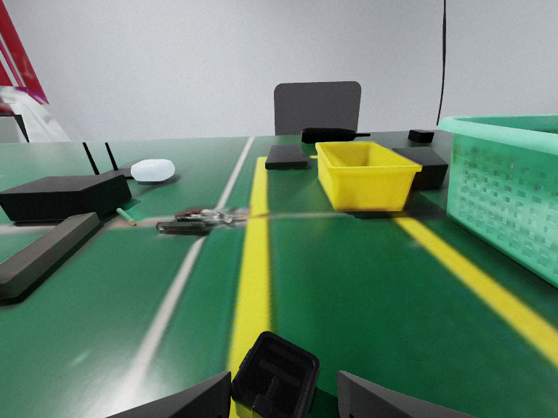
Input: Identify whichever of the small black open box seen at [287, 380] and the yellow bin seen at [379, 182] lies farther from the camera.
Output: yellow bin
Input: What's the 3D distance the small black open box seen at [287, 380] to the dark grey bar seen at [33, 267] in millimetres? Digits only.
Output: 214
Input: The dark grey bar seen at [33, 267] or point [556, 239]: which one is farther away from the camera?
Output: dark grey bar seen at [33, 267]
Input: Is the black screwdriver seen at [306, 138] in excess of 1300 mm from the lens?
Output: Nope
Input: From where the camera stands, is point [469, 191] or point [535, 231] closer?
Output: point [535, 231]
Input: How far away from the viewer does point [341, 390] sit in millimetres? Digits only.
Output: 83
Input: Depth of point [269, 165] from the viewer in millimetres? Digits only.
Output: 413
